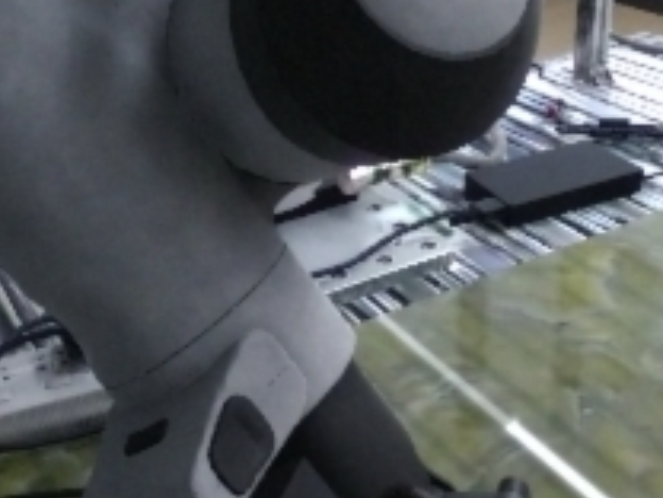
<question>Which of the spot at (384, 27) and the black power adapter seen at (514, 193) is at the front, depth-wise?</question>
<answer>The spot at (384, 27)</answer>
<question>does the spot at (594, 282) exceed 26 in in distance from the camera
Return a boolean.</question>
<answer>True</answer>
<question>What's the distance to the spot at (17, 55) from the camera position?</question>
<answer>12.2 in</answer>
<question>depth of the spot at (231, 59)</question>
<answer>12.1 in</answer>
<question>Who's farther from the camera here, the spot at (419, 135) or the spot at (243, 221)?</question>
<answer>The spot at (243, 221)</answer>
<question>Give me the range from the camera to the spot at (52, 298).</question>
<answer>13.0 in</answer>
<question>Checking: how far is the spot at (52, 298) from the black power adapter seen at (514, 193)?</question>
<answer>25.9 in</answer>
